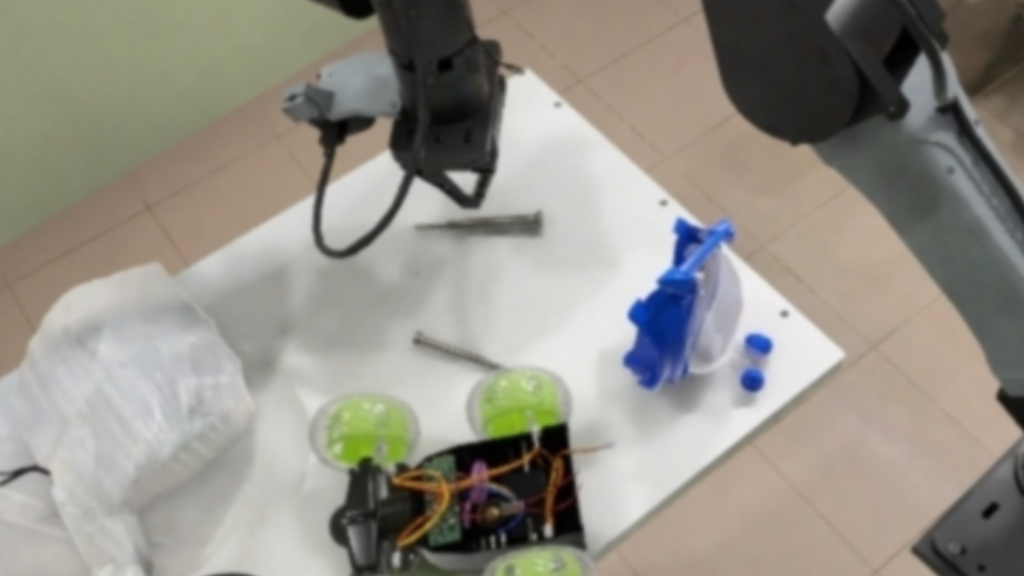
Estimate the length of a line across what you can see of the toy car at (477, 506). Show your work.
Actual size ≈ 15.7 cm
Edge pixels: (329, 530), (578, 490)
Size in the image = √((578 - 329)² + (530 - 490)²) = 252 px
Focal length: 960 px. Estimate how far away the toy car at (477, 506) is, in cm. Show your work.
Distance from the camera = focal length × actual size / size in the image = 960 × 15.7 / 252 = 59.8 cm
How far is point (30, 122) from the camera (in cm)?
191.3
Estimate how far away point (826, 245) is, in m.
1.949
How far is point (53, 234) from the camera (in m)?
2.048
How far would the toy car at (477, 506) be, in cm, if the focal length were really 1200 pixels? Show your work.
Distance from the camera = focal length × actual size / size in the image = 1200 × 15.7 / 252 = 74.8 cm
